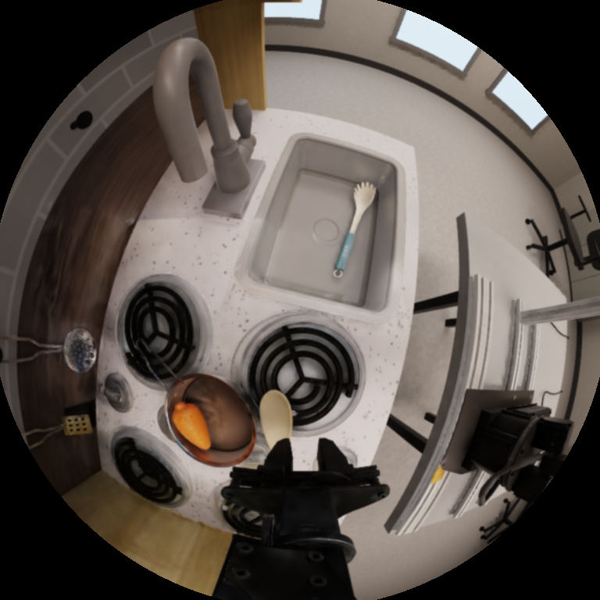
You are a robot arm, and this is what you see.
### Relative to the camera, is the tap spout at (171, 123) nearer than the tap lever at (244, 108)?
yep

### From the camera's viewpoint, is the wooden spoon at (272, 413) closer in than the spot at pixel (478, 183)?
yep

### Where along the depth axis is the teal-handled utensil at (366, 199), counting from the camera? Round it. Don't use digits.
thirty-two centimetres

